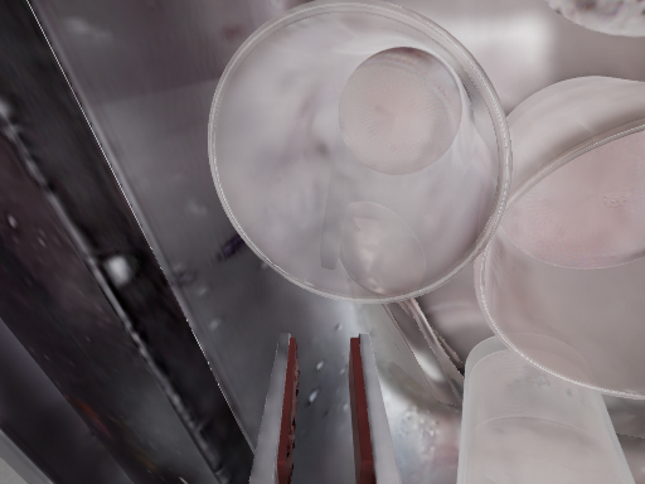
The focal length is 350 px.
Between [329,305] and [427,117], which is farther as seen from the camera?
[329,305]

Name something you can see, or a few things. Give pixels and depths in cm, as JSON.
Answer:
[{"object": "metal utensil", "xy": [449, 372], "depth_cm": 22.0}, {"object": "clear glass", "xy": [329, 177], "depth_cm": 13.6}]

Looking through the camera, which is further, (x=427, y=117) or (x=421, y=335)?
(x=421, y=335)

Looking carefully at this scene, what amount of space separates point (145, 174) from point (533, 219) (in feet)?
0.432

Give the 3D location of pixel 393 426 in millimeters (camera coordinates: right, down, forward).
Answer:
(51, 131, 251)

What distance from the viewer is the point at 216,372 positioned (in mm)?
145

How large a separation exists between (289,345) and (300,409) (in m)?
0.098

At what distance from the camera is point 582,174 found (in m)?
0.111

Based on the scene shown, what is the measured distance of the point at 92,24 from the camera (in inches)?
3.88

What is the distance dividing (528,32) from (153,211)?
0.151 m

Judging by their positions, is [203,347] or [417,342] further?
[417,342]

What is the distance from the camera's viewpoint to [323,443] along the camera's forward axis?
0.215 meters

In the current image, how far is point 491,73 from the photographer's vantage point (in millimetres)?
143

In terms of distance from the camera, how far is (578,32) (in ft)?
0.420

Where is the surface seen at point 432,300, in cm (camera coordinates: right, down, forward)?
(6.5, 3.4, 20.8)

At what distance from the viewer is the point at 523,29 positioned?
0.133 meters

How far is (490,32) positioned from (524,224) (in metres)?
0.076

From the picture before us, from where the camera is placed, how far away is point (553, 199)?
0.118 m
